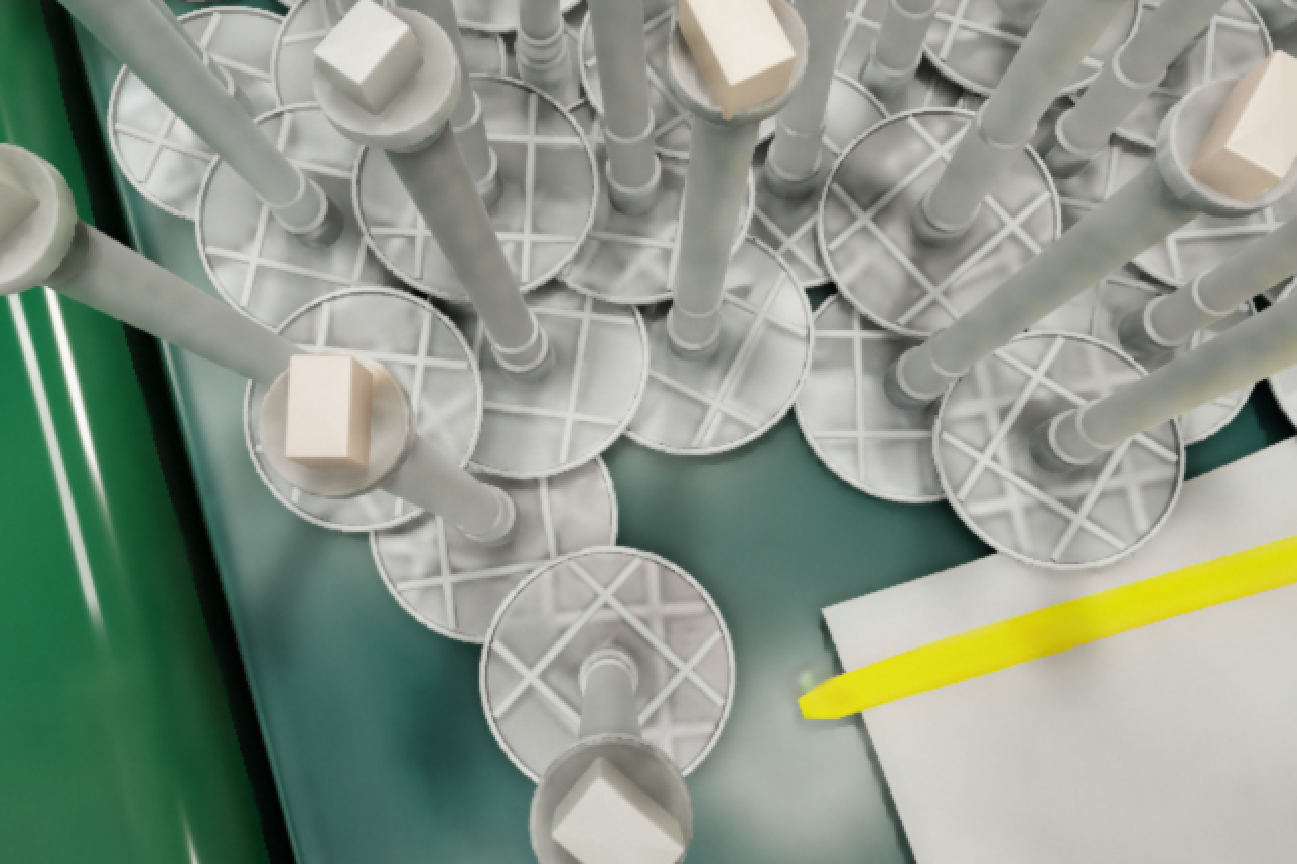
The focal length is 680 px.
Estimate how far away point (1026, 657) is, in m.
0.256
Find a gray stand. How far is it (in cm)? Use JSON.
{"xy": [597, 740], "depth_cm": 11.6}
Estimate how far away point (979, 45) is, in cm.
28.0
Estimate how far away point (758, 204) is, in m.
0.280
